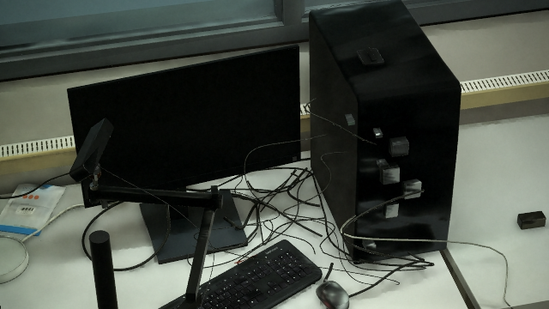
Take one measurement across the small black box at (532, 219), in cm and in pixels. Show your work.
Real size ≈ 7.4 cm
Opposite edges: (517, 222), (546, 218)
Size in the image = √((546 − 517)² + (222 − 218)²) = 29 px
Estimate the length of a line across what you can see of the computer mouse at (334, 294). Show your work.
Real size ≈ 6.1 cm
Opposite edges: (324, 305), (342, 287)
Size in the image = √((342 − 324)² + (305 − 287)²) = 25 px
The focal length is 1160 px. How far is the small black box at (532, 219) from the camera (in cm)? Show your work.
Distance = focal length × real size / size in the image = 1160 × 7.4 / 29 = 296.0 cm
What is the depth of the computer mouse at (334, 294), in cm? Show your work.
Distance = focal length × real size / size in the image = 1160 × 6.1 / 25 = 283.0 cm
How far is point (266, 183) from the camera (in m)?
3.17
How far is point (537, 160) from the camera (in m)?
3.23
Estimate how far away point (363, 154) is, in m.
2.68
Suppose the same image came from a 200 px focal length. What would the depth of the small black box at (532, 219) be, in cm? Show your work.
Distance = focal length × real size / size in the image = 200 × 7.4 / 29 = 51.0 cm
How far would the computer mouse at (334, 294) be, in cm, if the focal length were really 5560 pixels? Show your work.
Distance = focal length × real size / size in the image = 5560 × 6.1 / 25 = 1356.6 cm
